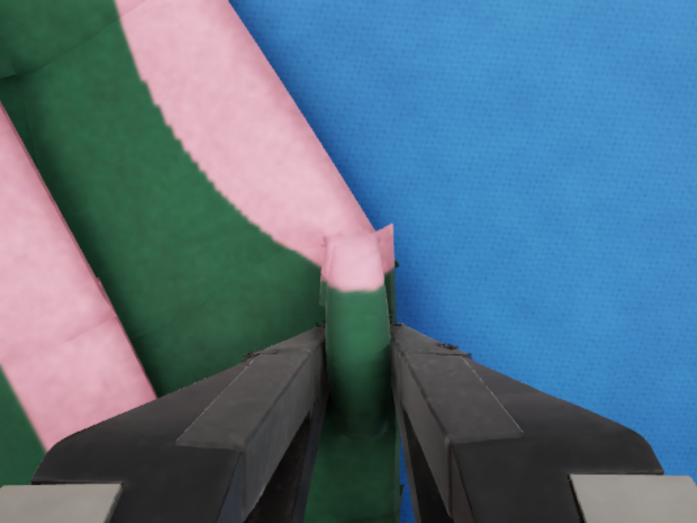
- Out of the spot at pixel (x=254, y=434) and the spot at pixel (x=212, y=294), which is closer in?
- The spot at pixel (x=254, y=434)
- When you look at this photo, can you tell me which of the two, the spot at pixel (x=670, y=21) or the spot at pixel (x=186, y=445), is positioned farther away from the camera that took it?
- The spot at pixel (x=670, y=21)
- Estimate the distance between the camera and the spot at pixel (x=561, y=215).
- 7.1 in
- Report the depth value at the spot at pixel (x=331, y=509).
- 6.9 in
- Are the camera and the spot at pixel (x=60, y=17) separated by more than 10 in?
- No
